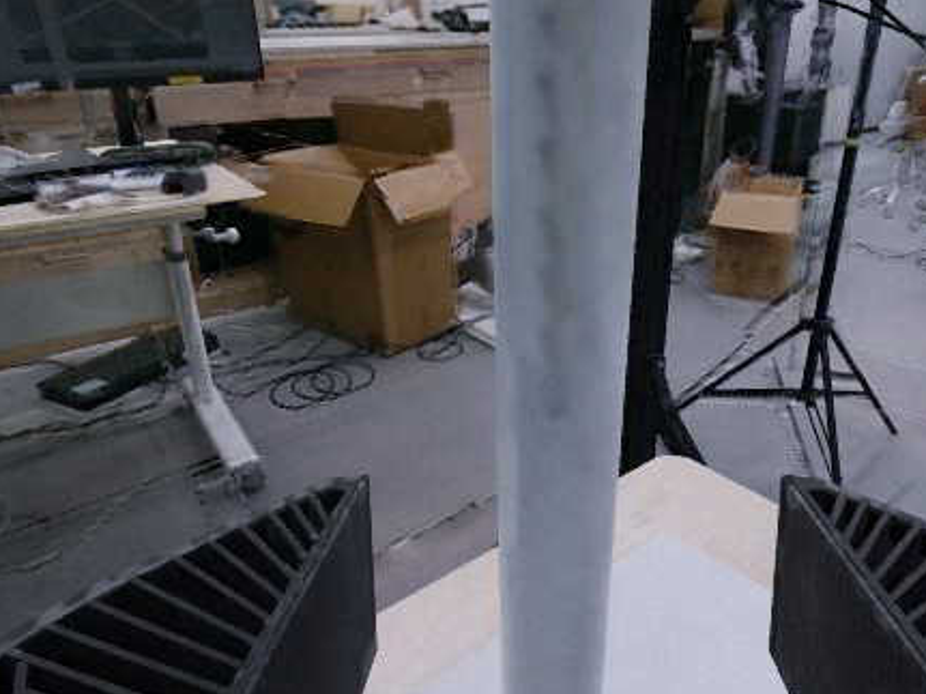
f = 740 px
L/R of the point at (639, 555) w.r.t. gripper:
Right.
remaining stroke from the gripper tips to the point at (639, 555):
325 millimeters.
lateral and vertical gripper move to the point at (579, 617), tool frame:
Right: 1 millimeter / down: 18 millimeters.
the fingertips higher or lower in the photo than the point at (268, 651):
Higher.
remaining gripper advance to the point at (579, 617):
9 millimeters.
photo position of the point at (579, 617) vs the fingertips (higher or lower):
Lower.
